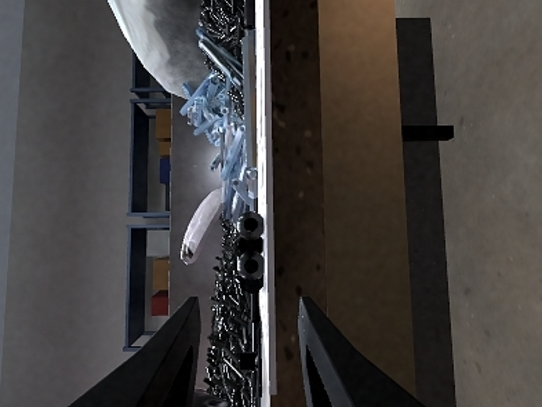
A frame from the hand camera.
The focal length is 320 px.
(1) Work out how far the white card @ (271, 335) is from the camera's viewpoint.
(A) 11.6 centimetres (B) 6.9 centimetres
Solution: (A) 11.6 centimetres
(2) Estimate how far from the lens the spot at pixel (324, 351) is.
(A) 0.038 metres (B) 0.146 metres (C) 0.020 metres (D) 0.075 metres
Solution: (D) 0.075 metres
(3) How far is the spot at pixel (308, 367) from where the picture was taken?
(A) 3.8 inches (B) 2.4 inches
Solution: (A) 3.8 inches
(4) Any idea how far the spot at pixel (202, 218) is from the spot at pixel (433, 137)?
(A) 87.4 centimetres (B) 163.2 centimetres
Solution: (A) 87.4 centimetres
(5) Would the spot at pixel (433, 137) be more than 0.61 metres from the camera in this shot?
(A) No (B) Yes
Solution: (B) Yes
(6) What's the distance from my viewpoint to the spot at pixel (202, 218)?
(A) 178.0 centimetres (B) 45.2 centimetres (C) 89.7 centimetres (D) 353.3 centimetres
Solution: (C) 89.7 centimetres
